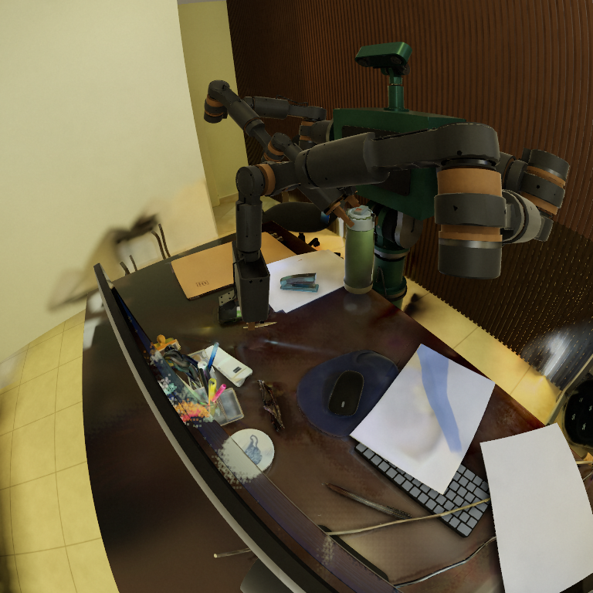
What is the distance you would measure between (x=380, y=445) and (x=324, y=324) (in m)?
0.36

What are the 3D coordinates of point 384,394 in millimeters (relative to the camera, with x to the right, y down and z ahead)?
(180, 199, 558)

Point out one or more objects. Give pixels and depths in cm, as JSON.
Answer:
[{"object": "black desktop monitor", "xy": [217, 469], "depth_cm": 7.4}, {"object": "tan envelope", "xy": [208, 275], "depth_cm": 98.0}, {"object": "teal stapler", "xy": [292, 281], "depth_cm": 86.6}]

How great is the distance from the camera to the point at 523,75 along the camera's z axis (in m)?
0.77

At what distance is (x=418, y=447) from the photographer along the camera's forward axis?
1.507 ft

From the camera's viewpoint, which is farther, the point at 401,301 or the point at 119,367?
the point at 401,301

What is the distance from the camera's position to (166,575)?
29.9 centimetres

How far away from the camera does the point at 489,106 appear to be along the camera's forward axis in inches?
40.21

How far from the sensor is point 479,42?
0.84 metres

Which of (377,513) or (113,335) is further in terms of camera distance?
(113,335)

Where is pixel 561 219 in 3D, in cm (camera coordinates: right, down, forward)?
(123.3, -35.7, 93.6)

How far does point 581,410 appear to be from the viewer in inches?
34.26

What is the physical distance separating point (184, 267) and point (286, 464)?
808 millimetres

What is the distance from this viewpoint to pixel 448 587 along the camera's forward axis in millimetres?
250

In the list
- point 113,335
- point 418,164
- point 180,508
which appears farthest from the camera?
point 113,335

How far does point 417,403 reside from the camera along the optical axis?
1.755 feet

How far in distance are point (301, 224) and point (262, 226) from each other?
70.5 cm

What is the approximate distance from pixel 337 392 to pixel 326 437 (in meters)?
0.09
